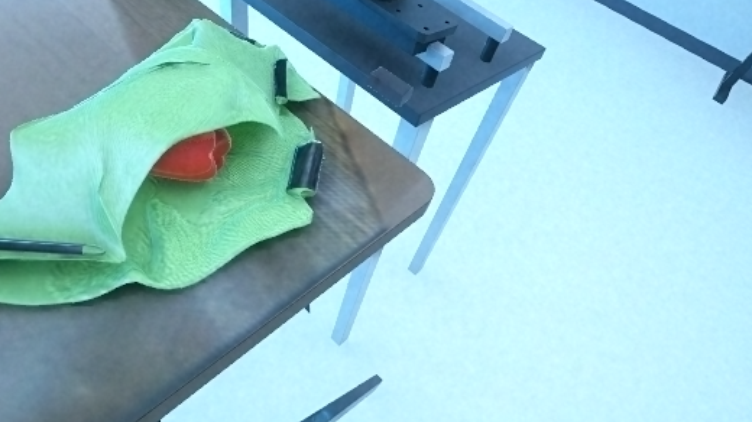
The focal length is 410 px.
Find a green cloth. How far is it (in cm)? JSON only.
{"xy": [91, 246], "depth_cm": 18.4}
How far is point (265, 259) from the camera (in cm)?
23.3
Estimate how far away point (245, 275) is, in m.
0.223
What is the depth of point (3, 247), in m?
0.171
